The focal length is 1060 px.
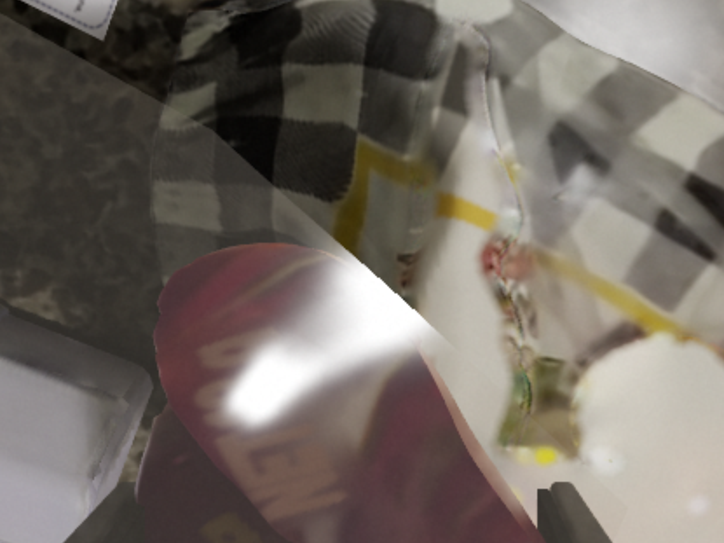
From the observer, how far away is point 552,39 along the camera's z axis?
11.46 inches

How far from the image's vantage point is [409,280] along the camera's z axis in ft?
0.939

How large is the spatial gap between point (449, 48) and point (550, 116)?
36mm

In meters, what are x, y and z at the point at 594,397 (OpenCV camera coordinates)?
(0.071, 0.038, 0.323)

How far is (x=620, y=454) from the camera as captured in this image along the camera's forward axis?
32.9 cm

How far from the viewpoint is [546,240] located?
307 mm

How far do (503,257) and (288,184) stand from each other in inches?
2.68

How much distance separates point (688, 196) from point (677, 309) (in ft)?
0.114

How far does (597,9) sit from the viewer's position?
291mm

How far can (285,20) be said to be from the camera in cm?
28.4

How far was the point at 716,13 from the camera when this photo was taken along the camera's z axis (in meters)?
0.291

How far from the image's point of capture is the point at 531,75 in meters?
0.293

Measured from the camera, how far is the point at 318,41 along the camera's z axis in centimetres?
28.3

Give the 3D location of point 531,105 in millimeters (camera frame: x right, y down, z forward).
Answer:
(48, -47, 294)

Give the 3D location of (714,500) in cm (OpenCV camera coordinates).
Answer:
(11.2, 7.2, 33.5)
